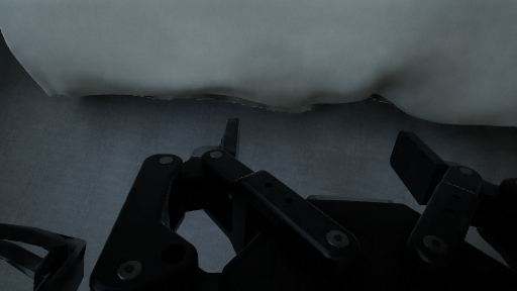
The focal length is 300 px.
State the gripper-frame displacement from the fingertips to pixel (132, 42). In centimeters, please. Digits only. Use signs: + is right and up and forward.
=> (-10.4, +4.6, +1.6)
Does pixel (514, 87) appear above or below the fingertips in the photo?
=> above
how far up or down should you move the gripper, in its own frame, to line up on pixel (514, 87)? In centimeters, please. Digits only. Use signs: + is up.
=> +2.1
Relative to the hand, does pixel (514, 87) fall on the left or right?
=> right
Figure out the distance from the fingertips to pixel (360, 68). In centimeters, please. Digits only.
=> 4.4
